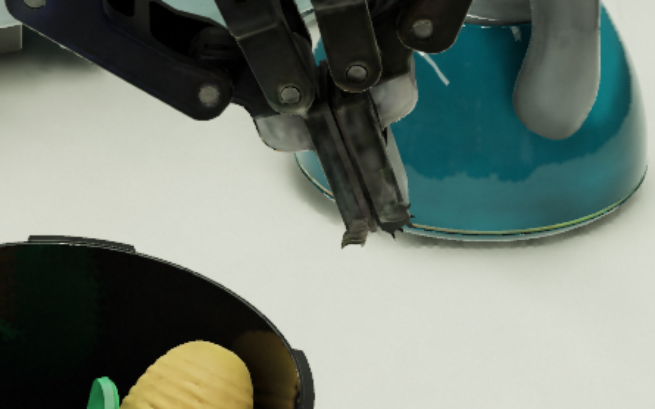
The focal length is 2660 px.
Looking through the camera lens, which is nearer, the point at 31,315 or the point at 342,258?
the point at 31,315

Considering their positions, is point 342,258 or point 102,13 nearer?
point 102,13

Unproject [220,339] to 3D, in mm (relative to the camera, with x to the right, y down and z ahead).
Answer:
(-29, 36, 719)

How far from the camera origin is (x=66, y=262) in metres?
0.721

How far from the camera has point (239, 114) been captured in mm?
986

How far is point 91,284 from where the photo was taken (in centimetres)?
72.5

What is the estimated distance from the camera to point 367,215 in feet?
2.117

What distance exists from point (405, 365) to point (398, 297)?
0.135ft

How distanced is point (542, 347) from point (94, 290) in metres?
0.182

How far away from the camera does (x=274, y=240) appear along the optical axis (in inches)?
35.61

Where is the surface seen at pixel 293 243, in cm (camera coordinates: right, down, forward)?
(-1.1, 1.3, 90.3)

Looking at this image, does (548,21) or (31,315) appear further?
(548,21)

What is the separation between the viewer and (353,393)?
2.699ft

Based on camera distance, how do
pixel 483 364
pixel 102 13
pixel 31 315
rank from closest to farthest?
pixel 102 13 → pixel 31 315 → pixel 483 364

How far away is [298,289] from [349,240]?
226mm

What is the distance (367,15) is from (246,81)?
0.035 metres

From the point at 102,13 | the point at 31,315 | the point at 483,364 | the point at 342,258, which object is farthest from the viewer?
the point at 342,258

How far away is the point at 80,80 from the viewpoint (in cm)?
100.7

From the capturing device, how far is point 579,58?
0.877 m

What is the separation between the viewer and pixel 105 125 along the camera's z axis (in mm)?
975

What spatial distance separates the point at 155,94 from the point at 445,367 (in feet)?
0.788

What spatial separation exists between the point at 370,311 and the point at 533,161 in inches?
3.10

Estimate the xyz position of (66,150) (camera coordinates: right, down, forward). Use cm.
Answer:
(-9.4, -1.9, 95.7)
